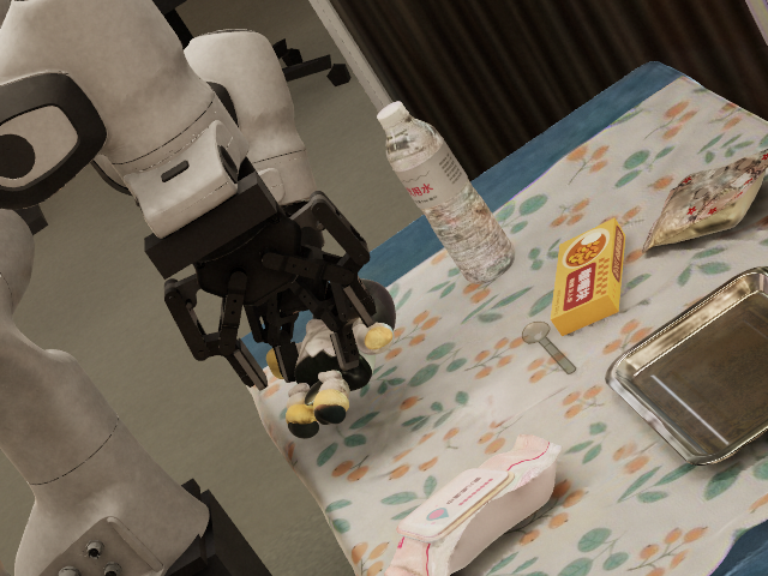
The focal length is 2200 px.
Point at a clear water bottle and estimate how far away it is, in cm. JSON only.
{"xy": [468, 228], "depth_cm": 228.5}
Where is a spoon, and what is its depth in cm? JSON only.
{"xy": [532, 331], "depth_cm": 216.6}
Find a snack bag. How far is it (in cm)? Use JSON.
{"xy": [684, 213], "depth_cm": 212.7}
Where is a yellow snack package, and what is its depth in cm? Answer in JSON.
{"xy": [595, 288], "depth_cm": 211.9}
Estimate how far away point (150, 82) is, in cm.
148.4
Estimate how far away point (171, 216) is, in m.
1.472
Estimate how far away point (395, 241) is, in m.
2.552
